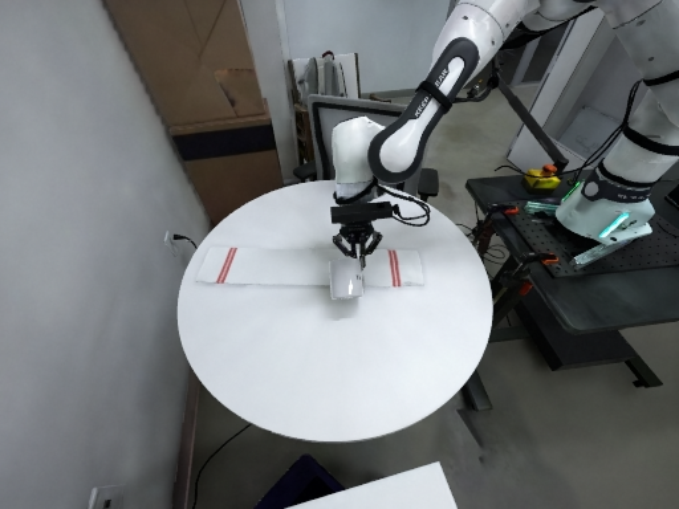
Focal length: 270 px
### Could you tell me how far apart pixel column 84, row 135 and pixel column 487, row 179 really are?
a) 688 millimeters b) 1901 millimeters c) 965 millimeters d) 1355 millimeters
d) 1355 millimeters

### Looking at this photo, what's the depth of pixel column 560, row 481?
a) 1059 millimeters b) 518 millimeters
a) 1059 millimeters

### Report the depth value at the white mug at column 352, row 281.
a) 658 millimeters b) 373 millimeters c) 1161 millimeters d) 211 millimeters
a) 658 millimeters

### Does the white towel at column 283, row 260 fall at a range of less than 2000 millimeters from the camera?
a) No b) Yes
b) Yes

### Depth to pixel column 268, row 146, please.
a) 1628 millimeters b) 1060 millimeters
a) 1628 millimeters

### Can you tell how far pixel column 452, row 422 is from the camera?
a) 1194 millimeters b) 593 millimeters
a) 1194 millimeters

### Which sits in front relative to the camera, pixel column 84, row 135 or pixel column 191, row 480?
a) pixel column 191, row 480 b) pixel column 84, row 135
b) pixel column 84, row 135

